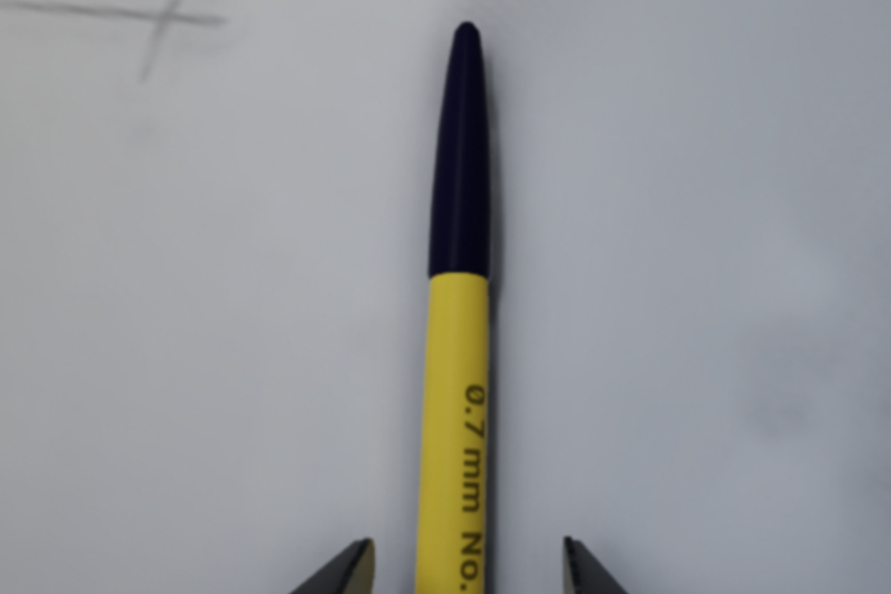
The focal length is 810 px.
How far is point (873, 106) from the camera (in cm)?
15.8
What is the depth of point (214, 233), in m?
0.148
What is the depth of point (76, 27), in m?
0.162
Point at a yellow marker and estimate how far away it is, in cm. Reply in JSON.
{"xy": [449, 525], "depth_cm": 12.3}
